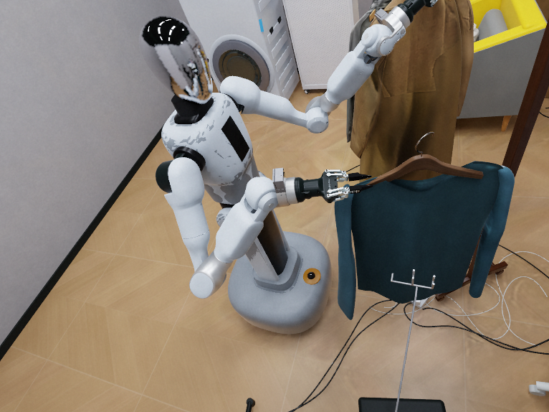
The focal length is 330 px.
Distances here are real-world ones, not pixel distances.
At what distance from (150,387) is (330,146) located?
6.911ft

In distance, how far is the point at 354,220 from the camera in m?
1.022

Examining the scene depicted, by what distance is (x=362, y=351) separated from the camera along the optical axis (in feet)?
5.629

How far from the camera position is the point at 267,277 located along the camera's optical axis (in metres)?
1.715

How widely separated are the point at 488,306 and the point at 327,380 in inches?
35.13

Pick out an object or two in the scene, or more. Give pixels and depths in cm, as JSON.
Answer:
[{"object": "brown hanger", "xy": [418, 164], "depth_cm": 79.7}, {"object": "dark teal garment", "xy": [419, 210], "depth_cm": 91.8}]

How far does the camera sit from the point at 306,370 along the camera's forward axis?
172.7 centimetres

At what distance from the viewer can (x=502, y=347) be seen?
156.3 cm

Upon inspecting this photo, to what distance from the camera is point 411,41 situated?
132.4 cm

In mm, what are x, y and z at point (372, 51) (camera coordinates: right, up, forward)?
(318, 502, 1086)

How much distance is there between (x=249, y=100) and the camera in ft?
3.974

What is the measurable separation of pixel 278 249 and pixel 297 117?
0.641 m

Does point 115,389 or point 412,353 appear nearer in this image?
point 412,353

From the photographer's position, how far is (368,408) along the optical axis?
38.69 inches

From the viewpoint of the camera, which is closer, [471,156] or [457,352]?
[457,352]

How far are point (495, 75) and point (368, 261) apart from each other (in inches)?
66.06

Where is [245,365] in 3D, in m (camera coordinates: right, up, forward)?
(-0.159, -0.871, 1.824)

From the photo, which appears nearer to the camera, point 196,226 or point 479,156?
point 196,226
